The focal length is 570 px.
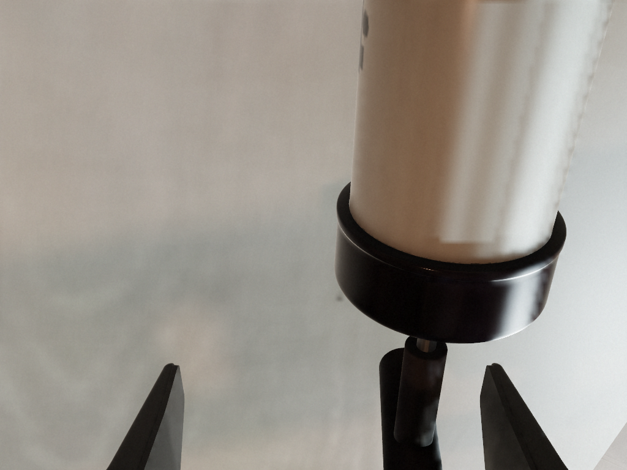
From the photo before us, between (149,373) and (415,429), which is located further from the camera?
(149,373)

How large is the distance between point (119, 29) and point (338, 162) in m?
0.079

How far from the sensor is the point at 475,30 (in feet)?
0.226

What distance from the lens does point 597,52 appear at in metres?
0.076

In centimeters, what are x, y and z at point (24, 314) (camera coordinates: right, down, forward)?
(-9.9, 2.7, 19.6)

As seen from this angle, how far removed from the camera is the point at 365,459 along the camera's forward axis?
28.2 cm

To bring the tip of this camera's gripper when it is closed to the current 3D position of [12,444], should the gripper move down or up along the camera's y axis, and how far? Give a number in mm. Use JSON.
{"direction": "down", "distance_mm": 49}

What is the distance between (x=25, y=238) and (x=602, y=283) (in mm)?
234

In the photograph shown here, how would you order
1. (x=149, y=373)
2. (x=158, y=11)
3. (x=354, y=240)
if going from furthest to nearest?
(x=149, y=373) → (x=158, y=11) → (x=354, y=240)

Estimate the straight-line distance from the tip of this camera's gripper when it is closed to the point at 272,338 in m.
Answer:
0.100

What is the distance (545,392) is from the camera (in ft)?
0.944

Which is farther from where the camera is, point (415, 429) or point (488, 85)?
point (415, 429)

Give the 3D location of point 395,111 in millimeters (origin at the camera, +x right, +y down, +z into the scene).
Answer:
(11, -17, 79)

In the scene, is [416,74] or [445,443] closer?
[416,74]

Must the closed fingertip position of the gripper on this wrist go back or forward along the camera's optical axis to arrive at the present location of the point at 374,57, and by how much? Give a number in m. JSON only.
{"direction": "back", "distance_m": 0.050}

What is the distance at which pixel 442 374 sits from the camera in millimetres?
118

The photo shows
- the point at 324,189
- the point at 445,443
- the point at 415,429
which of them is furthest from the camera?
the point at 445,443

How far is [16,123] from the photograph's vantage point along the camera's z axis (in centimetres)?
16.4

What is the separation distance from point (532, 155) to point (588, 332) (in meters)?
0.226

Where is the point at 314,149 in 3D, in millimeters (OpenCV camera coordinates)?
(0, -29, 190)

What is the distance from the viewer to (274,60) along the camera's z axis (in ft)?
0.566

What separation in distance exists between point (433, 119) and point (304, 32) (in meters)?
0.106

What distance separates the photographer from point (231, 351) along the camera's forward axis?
0.226 metres

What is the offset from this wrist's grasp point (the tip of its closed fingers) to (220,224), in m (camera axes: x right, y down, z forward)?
(-0.036, -0.037, 0.066)

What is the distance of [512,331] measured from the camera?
9.2 cm

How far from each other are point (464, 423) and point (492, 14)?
0.834ft

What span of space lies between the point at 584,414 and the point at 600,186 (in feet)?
0.466
